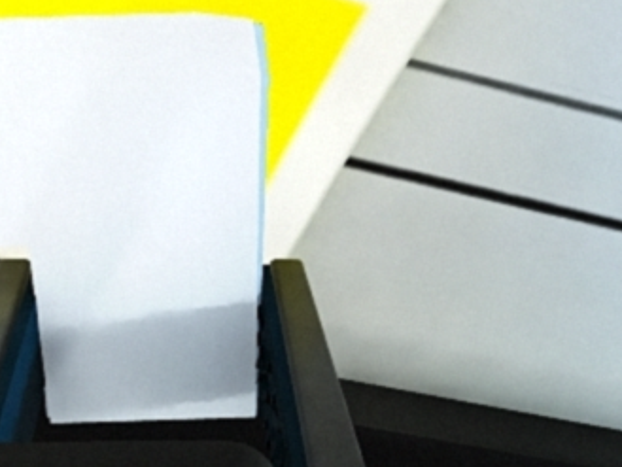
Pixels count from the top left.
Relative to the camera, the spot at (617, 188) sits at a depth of 0.21 m.
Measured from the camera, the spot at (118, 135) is 0.12 m away.
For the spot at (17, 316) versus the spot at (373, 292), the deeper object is the spot at (373, 292).
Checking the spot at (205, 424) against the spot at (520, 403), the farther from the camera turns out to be the spot at (520, 403).
